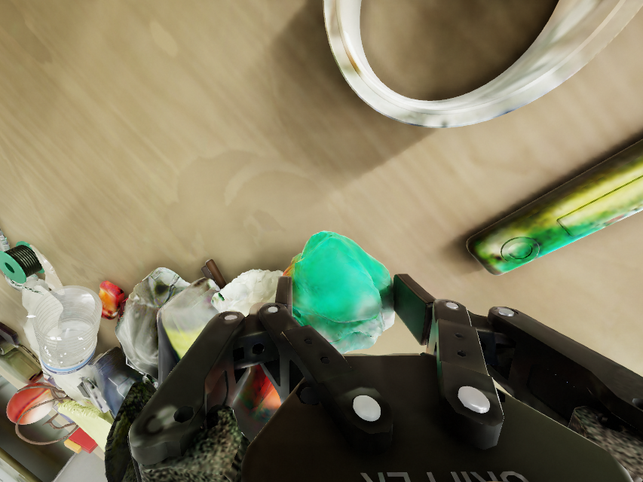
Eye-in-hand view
**Please state the horizontal and vertical adjustment that aligns the gripper's axis with the plastic water bottle seen at 71,306.
1) 10.4 inches left and 3.0 inches up 2) 10.4 inches right and 3.0 inches up 3) 10.4 inches right and 3.0 inches down 4) 10.4 inches left and 3.0 inches down**
4)

**Checking: how far is the plastic water bottle seen at 71,306 from my camera right now?
1) 6.9 inches 2) 11.8 inches**
2)

